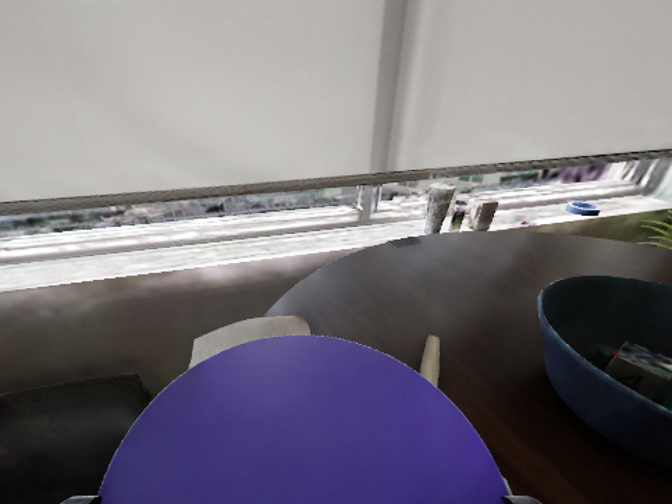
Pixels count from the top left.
When the cup at (434,205) and the surface at (84,293) are compared by distance to the camera, the closer is the surface at (84,293).
As for the surface at (270,351) and the surface at (96,308), the farther away is the surface at (96,308).
When the surface at (377,465) and the surface at (402,354) are compared by camera distance, the farther is the surface at (402,354).
Between the surface at (258,283) and the surface at (315,322), the more distant from the lens is the surface at (258,283).
The 3D distance between the surface at (258,283) and the cup at (434,205) comes to 57.7 cm.
